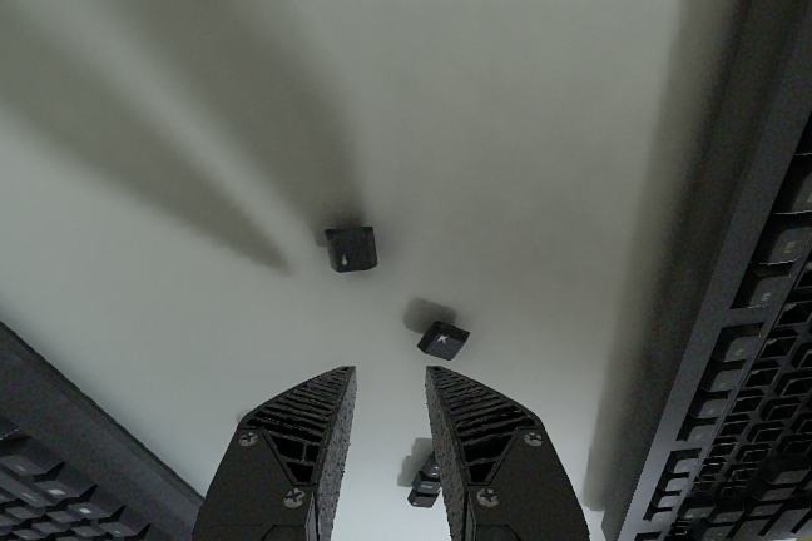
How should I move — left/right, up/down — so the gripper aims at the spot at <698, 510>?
174 mm to the right, then 113 mm down
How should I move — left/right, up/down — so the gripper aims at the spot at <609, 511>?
138 mm to the right, then 138 mm down
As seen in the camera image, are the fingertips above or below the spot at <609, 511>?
above
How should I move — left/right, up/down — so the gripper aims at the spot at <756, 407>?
166 mm to the right, then 29 mm down
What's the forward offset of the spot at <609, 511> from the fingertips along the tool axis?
63 mm
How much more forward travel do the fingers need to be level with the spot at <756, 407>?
19 mm
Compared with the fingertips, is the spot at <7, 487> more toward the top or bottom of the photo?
bottom
